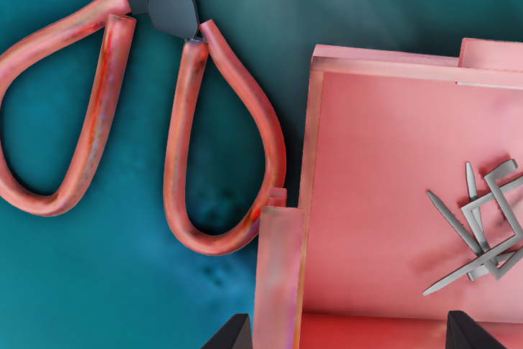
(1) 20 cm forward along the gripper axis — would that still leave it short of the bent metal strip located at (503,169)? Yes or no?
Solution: No
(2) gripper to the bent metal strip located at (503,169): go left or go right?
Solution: Right
